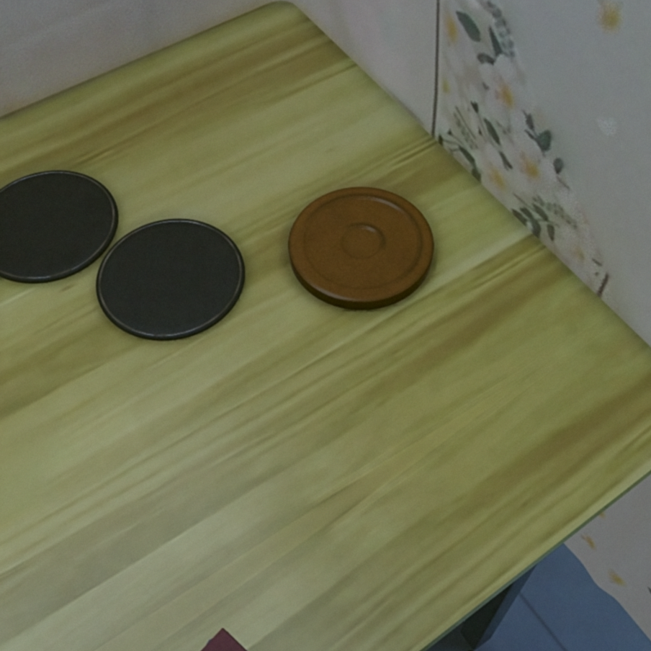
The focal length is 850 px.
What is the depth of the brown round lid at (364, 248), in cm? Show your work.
Real size ≈ 11.1 cm
Edges: (288, 248), (434, 248)
Apparent size = 434 − 288 = 146 px
Distance from the camera = focal length × real size ÷ apparent size = 850 × 11.1 ÷ 146 = 64.6 cm
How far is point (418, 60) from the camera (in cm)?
67.2
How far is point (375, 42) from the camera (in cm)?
72.2
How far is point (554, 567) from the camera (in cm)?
127.5
